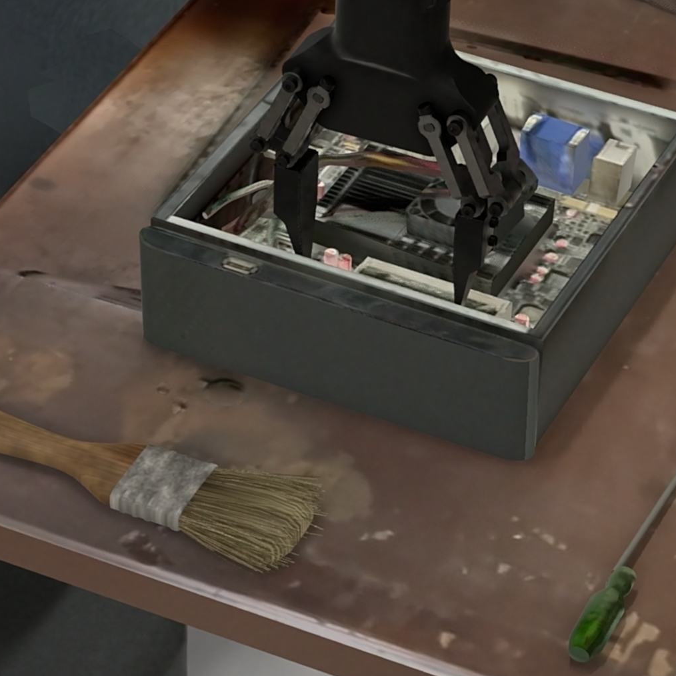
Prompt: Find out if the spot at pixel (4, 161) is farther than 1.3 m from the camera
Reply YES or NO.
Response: YES

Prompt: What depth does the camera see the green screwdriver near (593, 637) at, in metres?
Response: 1.29

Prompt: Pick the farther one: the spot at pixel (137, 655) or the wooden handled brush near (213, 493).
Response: spot at pixel (137, 655)

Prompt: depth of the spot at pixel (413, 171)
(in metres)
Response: 1.48

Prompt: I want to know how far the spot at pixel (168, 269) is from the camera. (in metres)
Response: 1.43

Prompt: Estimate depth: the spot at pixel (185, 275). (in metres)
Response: 1.42

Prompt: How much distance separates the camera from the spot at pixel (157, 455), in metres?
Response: 1.38

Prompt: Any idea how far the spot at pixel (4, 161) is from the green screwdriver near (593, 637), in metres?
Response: 0.88

